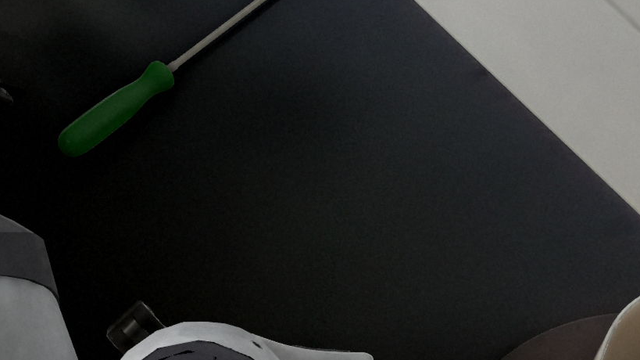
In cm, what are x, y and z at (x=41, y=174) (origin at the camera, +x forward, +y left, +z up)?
(94.0, 20.5, 0.4)

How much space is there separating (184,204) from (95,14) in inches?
7.01

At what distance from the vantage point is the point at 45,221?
92.4 cm

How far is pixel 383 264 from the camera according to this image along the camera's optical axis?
95.2 centimetres

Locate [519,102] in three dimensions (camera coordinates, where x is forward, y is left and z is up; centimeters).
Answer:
(103.4, -16.2, 6.3)

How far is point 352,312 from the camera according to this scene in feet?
3.056

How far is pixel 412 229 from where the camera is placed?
969 millimetres

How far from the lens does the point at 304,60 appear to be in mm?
1019

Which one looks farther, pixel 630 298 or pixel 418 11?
pixel 418 11

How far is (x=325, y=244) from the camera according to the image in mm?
952

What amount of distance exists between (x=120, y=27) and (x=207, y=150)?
127 mm

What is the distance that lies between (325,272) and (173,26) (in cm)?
23.7

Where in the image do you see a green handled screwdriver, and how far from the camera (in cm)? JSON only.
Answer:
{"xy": [84, 130], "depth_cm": 93.5}

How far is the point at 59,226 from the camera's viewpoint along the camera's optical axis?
924mm

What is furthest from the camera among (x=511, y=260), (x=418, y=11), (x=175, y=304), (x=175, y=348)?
(x=418, y=11)

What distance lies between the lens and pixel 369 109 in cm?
100.9

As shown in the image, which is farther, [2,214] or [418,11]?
[418,11]

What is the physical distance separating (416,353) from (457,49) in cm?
26.7
